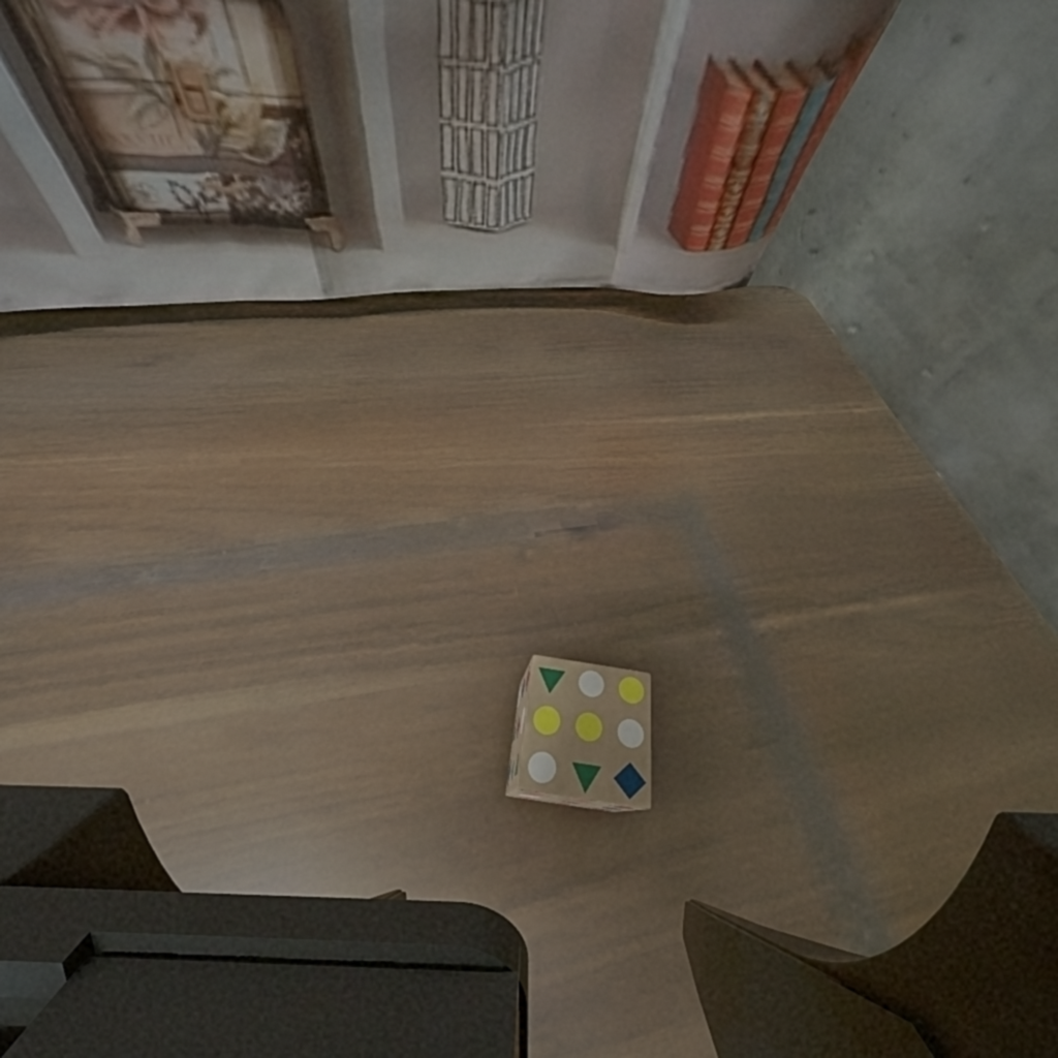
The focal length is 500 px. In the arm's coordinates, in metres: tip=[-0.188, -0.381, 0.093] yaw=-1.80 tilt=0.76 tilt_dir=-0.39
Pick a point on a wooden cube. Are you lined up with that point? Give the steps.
Wooden cube: at (562, 735)
Going straight down, the gripper lands at: (506, 873)
Gap right in the picture: about 0.017 m
Gap up in the picture: about 0.053 m
Picture right, in the arm's axes = (cos(yaw), sin(yaw)) = (cos(-1.80), sin(-1.80)) = (-0.227, -0.974)
Picture up, in the arm's axes = (-sin(yaw), cos(yaw)) = (0.974, -0.227)
Move = gap right * picture right + gap up * picture up = 0.017 * (-0.227, -0.974) + 0.053 * (0.974, -0.227) = (0.048, -0.029) m
Target = tip + move = (-0.188, -0.381) + (0.048, -0.029) = (-0.140, -0.410) m
Length of the move = sqrt(0.048^2 + (-0.029)^2) = 0.056 m
Lined up (within 0.02 m)? 0.056 >= 0.02, so no
